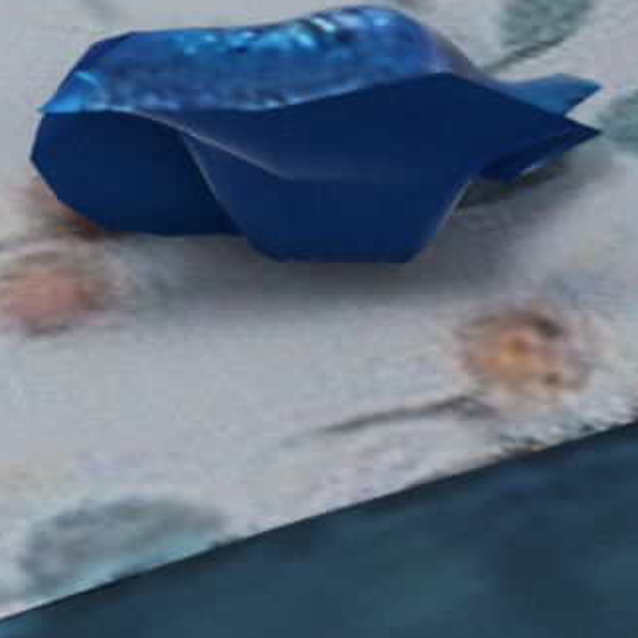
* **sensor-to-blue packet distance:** 70.1 cm
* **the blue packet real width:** 3.7 cm
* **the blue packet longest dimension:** 8.1 cm
